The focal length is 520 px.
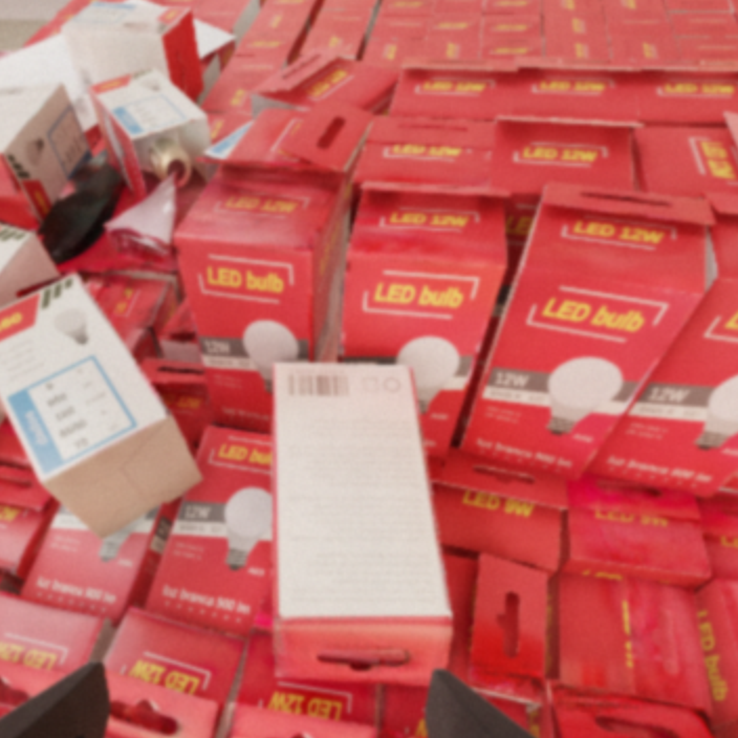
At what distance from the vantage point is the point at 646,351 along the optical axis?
0.23m

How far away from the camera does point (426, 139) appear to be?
288 mm

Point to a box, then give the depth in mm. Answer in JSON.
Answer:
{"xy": [376, 588], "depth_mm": 157}

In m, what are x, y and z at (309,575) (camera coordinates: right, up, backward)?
(-0.021, -0.069, -0.156)

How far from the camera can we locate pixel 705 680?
21.5 cm

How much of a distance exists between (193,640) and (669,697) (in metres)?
0.20

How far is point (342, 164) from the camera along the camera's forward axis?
0.27 metres

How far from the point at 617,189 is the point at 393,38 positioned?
50.1 cm

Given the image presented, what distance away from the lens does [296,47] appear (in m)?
0.69

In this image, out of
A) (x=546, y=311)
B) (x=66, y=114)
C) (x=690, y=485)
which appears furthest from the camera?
(x=66, y=114)

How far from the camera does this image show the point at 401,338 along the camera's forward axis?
0.24 metres

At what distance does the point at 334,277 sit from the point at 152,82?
30.2 centimetres

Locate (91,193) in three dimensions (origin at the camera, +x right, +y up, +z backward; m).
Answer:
(-0.228, 0.124, -0.439)

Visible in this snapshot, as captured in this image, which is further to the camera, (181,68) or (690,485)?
(181,68)

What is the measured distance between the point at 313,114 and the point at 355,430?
162 millimetres

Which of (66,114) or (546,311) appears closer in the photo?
(546,311)

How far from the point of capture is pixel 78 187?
44.6 cm

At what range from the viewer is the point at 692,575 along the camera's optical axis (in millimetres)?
242
